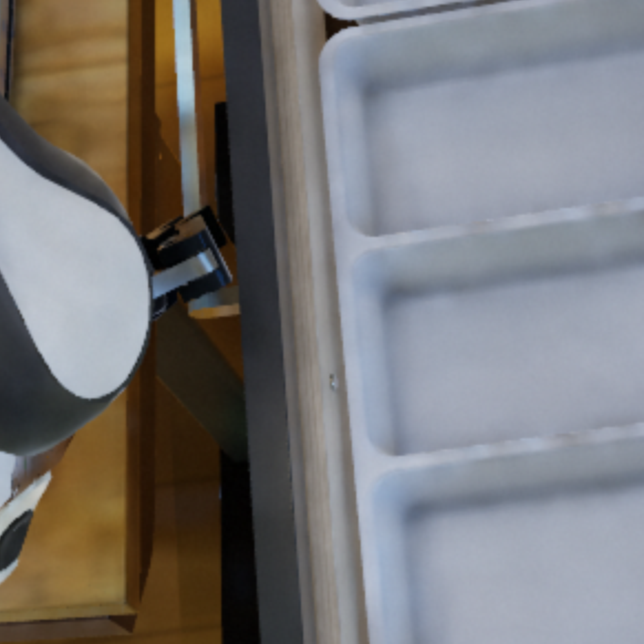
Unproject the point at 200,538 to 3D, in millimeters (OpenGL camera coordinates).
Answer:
(-111, -198, -1794)

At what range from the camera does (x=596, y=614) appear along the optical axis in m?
0.943

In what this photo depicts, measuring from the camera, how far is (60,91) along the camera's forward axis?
43.97 inches

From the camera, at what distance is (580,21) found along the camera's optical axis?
1022 mm

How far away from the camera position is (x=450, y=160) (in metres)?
1.041

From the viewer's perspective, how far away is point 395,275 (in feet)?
3.297

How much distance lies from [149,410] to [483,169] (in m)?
0.236

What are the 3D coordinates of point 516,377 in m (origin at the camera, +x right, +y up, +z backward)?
(0.099, -0.028, -0.993)

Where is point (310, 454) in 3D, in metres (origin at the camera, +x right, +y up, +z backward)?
(-0.005, -0.061, -0.905)

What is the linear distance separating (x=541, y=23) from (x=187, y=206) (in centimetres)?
21.5

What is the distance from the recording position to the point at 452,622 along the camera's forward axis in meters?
0.955

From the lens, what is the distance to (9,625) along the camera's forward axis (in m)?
1.051

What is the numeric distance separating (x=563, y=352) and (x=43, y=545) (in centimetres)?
28.9

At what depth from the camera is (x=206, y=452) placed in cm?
182.1

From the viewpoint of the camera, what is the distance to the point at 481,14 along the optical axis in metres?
1.015

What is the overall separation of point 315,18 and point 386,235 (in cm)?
14.7
